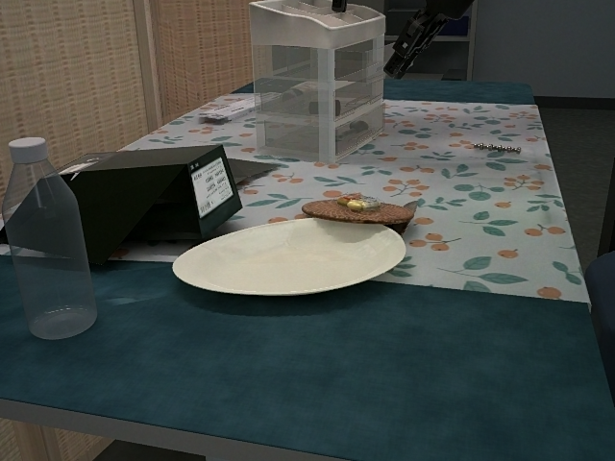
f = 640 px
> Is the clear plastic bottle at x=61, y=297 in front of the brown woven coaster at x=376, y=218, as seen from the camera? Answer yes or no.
yes
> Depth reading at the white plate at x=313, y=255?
about 74 cm
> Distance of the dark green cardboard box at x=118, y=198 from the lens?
about 74 cm
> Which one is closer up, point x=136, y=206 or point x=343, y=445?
point x=343, y=445
